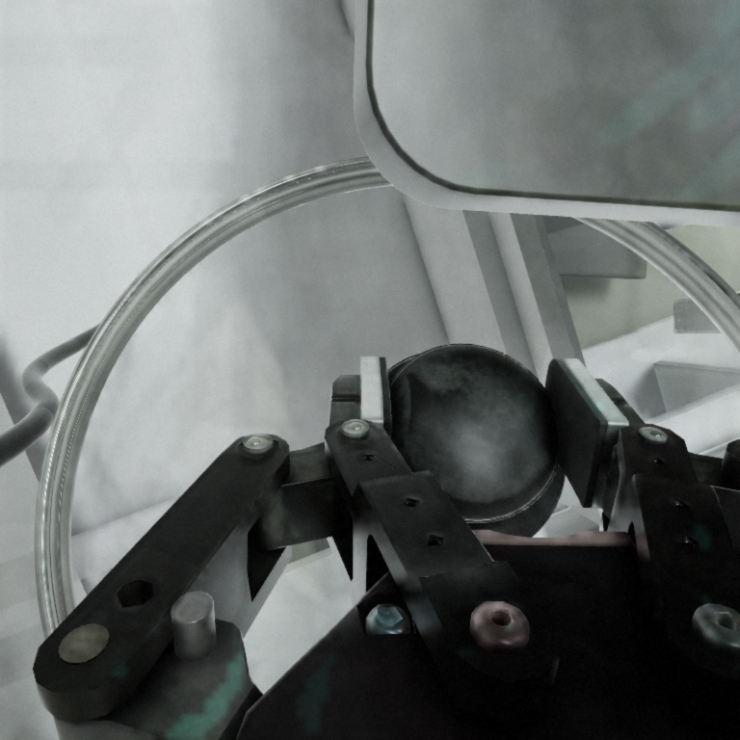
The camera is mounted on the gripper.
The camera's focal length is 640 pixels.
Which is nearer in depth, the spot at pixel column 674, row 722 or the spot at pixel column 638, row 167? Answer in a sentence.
The spot at pixel column 674, row 722 and the spot at pixel column 638, row 167 differ in depth, and the closer of them is the spot at pixel column 674, row 722.
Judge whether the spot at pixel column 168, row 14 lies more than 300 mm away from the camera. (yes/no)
Yes.
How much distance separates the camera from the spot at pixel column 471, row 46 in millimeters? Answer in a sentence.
The camera sees the spot at pixel column 471, row 46 at a depth of 119 mm.
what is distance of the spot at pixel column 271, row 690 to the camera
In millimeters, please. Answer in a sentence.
The image puts the spot at pixel column 271, row 690 at a depth of 74 mm.
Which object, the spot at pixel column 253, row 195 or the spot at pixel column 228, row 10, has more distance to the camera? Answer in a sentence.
When the spot at pixel column 253, row 195 and the spot at pixel column 228, row 10 are compared by camera distance, the farther is the spot at pixel column 228, row 10.
